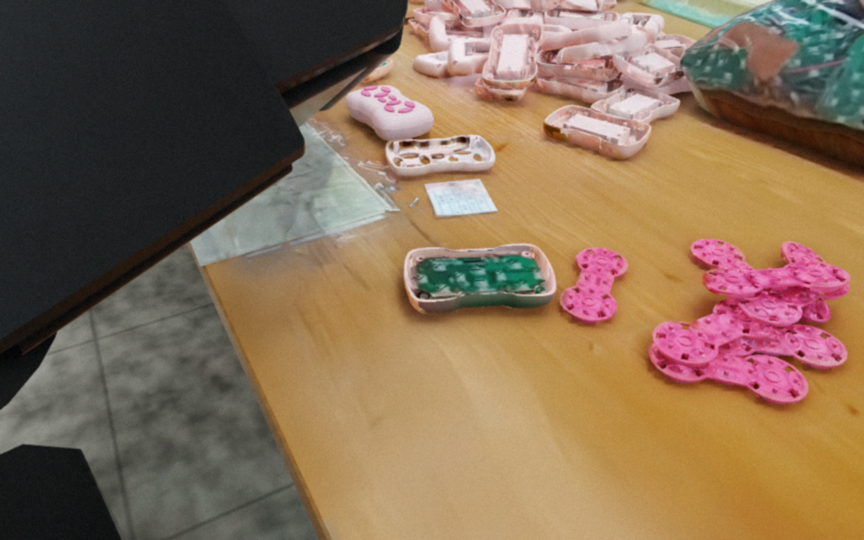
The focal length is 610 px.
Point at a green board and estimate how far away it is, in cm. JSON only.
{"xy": [518, 276], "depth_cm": 36.2}
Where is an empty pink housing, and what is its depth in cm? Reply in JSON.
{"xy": [598, 125], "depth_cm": 55.2}
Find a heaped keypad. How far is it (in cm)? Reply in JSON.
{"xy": [730, 369], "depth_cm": 31.6}
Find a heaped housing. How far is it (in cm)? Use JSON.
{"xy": [649, 62], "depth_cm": 63.3}
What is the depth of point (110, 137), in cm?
15.8
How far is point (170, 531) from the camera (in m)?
1.051
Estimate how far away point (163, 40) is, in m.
0.178
